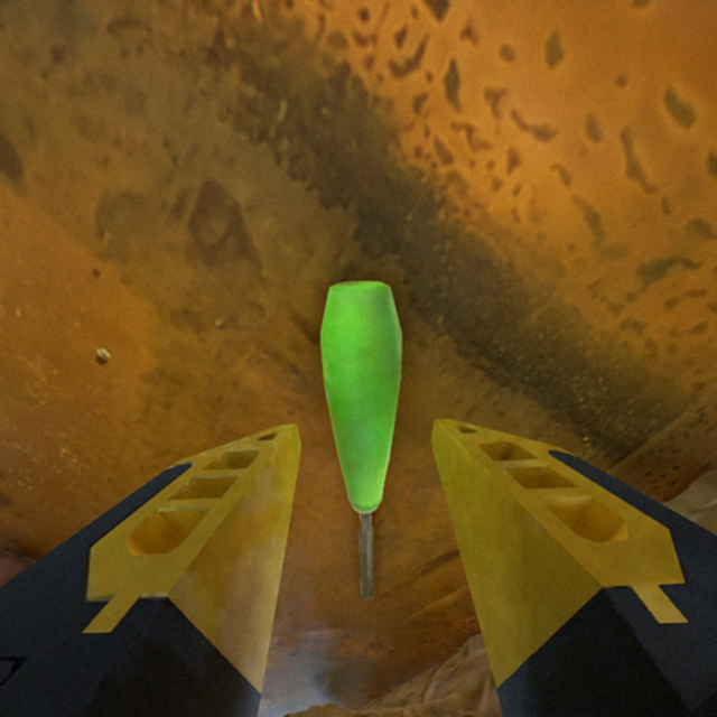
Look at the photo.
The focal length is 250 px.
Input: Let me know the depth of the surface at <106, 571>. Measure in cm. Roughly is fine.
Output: 4 cm.
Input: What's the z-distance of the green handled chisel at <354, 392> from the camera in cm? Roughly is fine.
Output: 9 cm.
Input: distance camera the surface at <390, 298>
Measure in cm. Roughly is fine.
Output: 9 cm.
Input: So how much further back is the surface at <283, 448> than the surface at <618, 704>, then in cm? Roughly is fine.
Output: 5 cm.
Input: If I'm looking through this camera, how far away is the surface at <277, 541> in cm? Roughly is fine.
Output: 7 cm.
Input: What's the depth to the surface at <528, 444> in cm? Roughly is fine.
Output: 7 cm.
